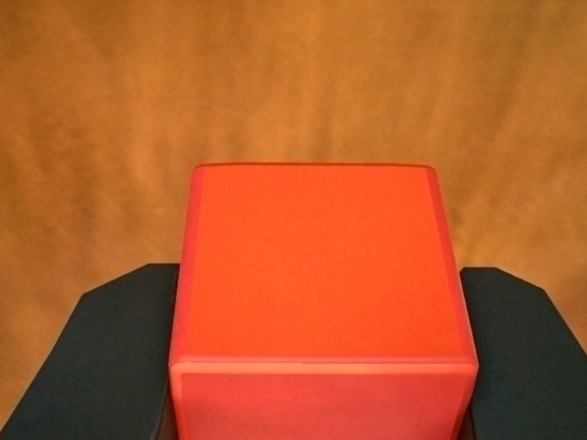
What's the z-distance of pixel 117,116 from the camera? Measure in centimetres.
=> 16.3
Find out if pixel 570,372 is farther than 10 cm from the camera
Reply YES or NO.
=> NO
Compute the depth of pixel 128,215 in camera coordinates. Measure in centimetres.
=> 18.3
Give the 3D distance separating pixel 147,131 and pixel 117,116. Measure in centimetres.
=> 0.7
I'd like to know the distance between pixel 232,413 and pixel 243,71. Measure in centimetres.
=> 9.2
